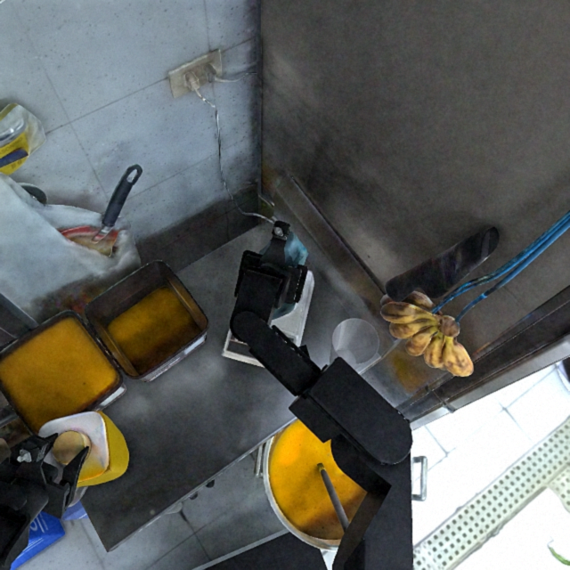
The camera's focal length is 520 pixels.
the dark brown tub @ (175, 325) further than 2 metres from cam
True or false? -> false
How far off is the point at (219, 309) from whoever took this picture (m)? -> 1.186
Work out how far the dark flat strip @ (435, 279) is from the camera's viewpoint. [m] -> 0.760
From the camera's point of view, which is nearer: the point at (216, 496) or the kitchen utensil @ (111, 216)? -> kitchen utensil @ (111, 216)
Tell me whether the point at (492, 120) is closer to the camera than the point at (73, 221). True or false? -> true
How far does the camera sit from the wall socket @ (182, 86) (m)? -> 1.046
